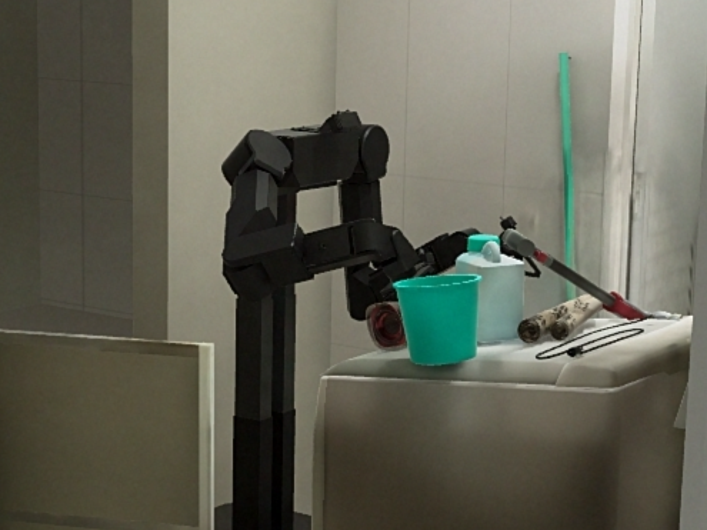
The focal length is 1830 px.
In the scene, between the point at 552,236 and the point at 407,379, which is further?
the point at 552,236

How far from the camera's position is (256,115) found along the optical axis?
5.00 m

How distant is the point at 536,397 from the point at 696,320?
356 mm

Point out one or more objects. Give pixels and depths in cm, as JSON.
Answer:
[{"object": "turquoise tub", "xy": [426, 302], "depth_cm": 337.9}, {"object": "long green pole", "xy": [566, 137], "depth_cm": 485.4}]

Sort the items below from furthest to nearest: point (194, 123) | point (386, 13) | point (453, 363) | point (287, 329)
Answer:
point (386, 13), point (194, 123), point (287, 329), point (453, 363)

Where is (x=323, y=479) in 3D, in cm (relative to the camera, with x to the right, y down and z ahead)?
(-5.8, 41.7, 356.1)

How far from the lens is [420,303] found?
11.103ft

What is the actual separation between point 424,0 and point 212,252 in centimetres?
92.1

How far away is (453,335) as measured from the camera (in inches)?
133.50

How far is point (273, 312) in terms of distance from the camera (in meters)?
4.36

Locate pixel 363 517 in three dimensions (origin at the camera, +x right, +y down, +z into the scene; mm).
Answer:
(19, 485, 3509)

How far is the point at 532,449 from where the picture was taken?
129.26 inches

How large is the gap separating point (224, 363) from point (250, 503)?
28.45 inches

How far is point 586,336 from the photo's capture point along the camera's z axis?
11.752 ft

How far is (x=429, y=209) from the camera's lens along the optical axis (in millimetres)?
5177

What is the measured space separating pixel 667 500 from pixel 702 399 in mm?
414

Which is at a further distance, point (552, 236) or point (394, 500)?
point (552, 236)

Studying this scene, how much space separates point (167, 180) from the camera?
471.3 centimetres
